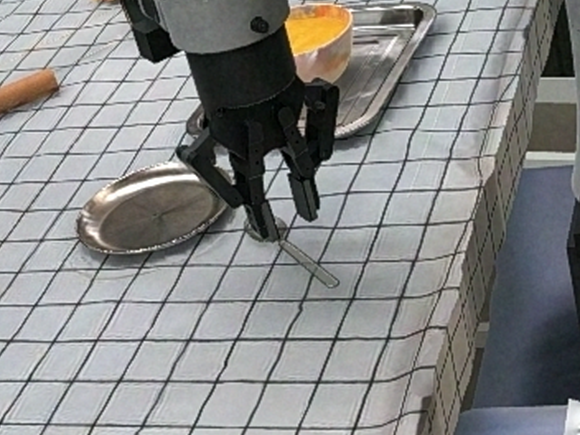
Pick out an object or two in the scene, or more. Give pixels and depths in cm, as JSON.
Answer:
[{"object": "silver metal plate", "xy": [160, 193], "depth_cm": 130.4}]

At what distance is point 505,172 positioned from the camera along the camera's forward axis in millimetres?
1263

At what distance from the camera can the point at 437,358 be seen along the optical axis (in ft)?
3.341

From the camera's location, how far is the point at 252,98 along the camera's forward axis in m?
1.067

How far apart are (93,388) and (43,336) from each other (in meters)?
0.094

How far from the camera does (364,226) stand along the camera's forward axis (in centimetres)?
118.2

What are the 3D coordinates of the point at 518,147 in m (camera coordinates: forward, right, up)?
(1.323, 0.202, 0.062)

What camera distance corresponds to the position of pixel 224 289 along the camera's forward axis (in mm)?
1155

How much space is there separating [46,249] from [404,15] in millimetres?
441

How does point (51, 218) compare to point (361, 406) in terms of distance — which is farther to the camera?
point (51, 218)

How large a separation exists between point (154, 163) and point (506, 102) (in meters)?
0.320

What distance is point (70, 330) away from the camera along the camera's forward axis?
3.801ft

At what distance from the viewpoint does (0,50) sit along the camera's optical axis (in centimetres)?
167.3

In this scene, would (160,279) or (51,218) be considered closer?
(160,279)

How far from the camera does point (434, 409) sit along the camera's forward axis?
991 mm

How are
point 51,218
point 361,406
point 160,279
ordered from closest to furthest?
point 361,406 < point 160,279 < point 51,218

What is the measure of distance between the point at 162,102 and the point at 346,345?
0.480 m

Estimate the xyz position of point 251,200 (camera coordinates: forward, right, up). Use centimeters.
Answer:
(112.4, -2.9, 1.3)
